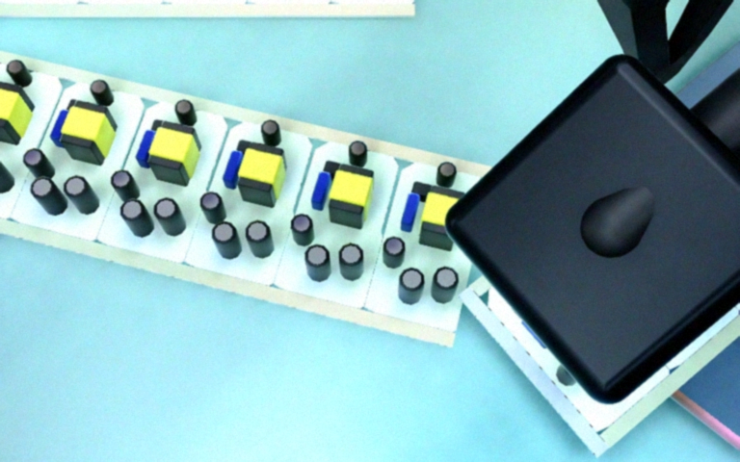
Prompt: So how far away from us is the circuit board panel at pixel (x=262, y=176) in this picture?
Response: 0.302 metres

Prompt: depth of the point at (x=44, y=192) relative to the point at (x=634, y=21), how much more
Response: 0.080 metres

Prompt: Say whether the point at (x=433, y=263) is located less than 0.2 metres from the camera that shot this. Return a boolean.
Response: false

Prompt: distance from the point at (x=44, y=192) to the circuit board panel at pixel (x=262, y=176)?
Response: 0.068 metres

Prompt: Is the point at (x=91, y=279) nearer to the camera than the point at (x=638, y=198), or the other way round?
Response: the point at (x=638, y=198)

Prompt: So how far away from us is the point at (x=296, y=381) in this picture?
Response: 0.296 metres

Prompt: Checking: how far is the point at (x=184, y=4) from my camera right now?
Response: 0.341 metres

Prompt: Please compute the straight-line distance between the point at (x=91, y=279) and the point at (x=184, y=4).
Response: 0.105 metres

